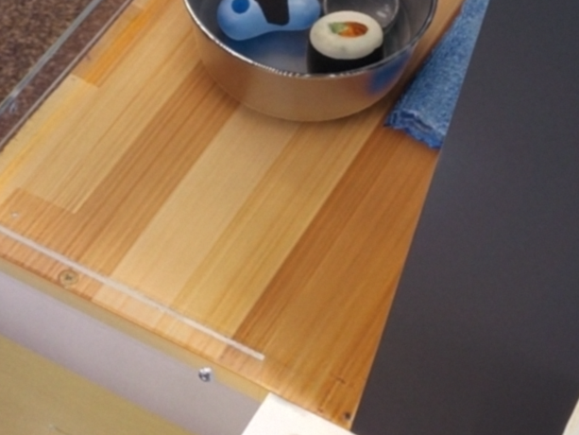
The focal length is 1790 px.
Question: Based on this photo, what's the distance between pixel (312,323) and pixel (36,140) in cm?
Answer: around 15.3 centimetres

Question: Q: distance between pixel (201,121) and pixel (279,168) in cm?
Answer: around 4.3 centimetres

Question: what is distance between pixel (223,241) and pixel (58,329)
Measure in cm.
Answer: around 8.1 centimetres

Question: i need the depth for pixel (279,168)
Measure in cm.
Answer: around 79.7 centimetres

